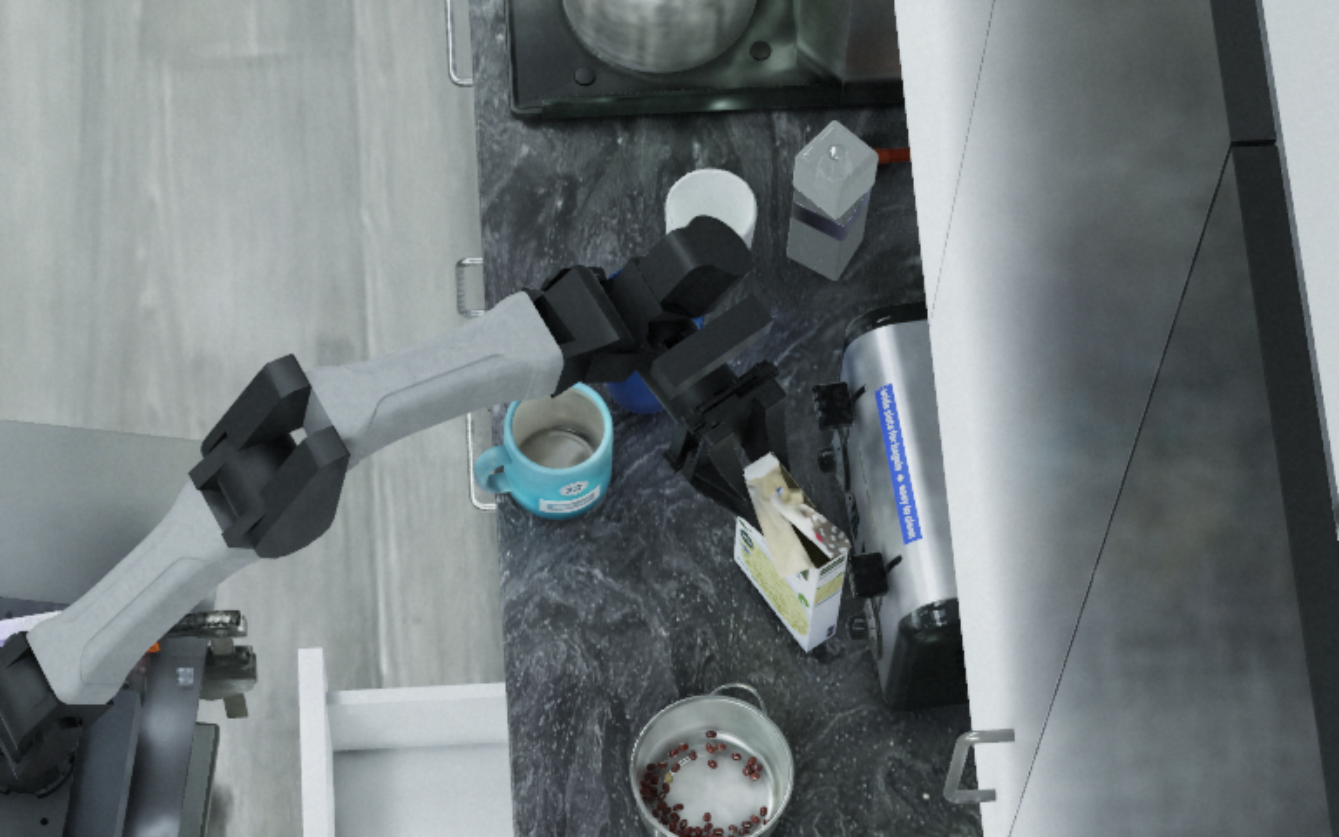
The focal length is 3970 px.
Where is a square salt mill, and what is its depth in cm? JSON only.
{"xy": [808, 229], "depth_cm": 311.6}
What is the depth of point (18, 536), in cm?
318.5
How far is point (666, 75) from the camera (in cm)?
322.8
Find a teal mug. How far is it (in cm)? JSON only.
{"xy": [570, 461], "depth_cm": 308.4}
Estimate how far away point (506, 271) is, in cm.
316.2
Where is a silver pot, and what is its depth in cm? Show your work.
Location: (663, 729)
Edge pixels: (631, 759), (793, 759)
Apparent size = 793 − 631 = 162 px
Actual size ≈ 12.0 cm
Depth = focal length × actual size ÷ apparent size = 3970 × 12.0 ÷ 162 = 294.1 cm
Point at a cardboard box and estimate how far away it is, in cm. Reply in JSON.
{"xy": [813, 590], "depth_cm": 290.2}
